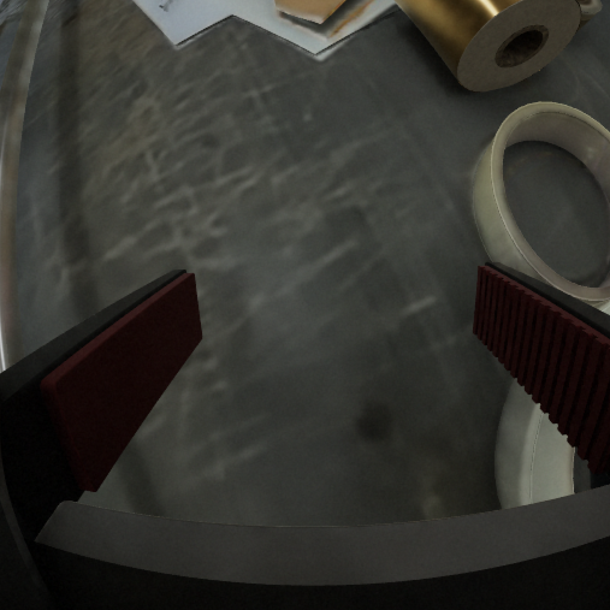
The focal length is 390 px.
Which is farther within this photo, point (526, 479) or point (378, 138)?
point (378, 138)

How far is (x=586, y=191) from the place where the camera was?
0.160m

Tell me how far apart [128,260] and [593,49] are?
31.3 centimetres

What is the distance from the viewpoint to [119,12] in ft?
0.634

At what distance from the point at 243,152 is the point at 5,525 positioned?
17.6 cm

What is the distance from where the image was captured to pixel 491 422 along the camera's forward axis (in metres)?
0.149

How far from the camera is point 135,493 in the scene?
153 mm

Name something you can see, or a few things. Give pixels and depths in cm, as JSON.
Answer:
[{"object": "gold foil roll", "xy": [480, 15], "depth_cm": 11.5}]

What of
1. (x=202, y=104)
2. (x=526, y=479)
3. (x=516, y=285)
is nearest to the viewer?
(x=516, y=285)

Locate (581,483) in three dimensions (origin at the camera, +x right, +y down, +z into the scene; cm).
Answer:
(13.2, 8.6, 14.2)

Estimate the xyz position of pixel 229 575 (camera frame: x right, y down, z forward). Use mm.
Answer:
(-5, 17, 20)

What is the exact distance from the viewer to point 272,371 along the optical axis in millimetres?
158

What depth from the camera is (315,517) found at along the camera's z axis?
148 millimetres

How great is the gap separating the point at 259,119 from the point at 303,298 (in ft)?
0.295

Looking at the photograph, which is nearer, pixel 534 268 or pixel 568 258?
pixel 534 268

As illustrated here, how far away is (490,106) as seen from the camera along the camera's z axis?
0.169m

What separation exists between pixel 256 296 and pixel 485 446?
11.7 centimetres

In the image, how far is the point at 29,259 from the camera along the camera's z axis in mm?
172
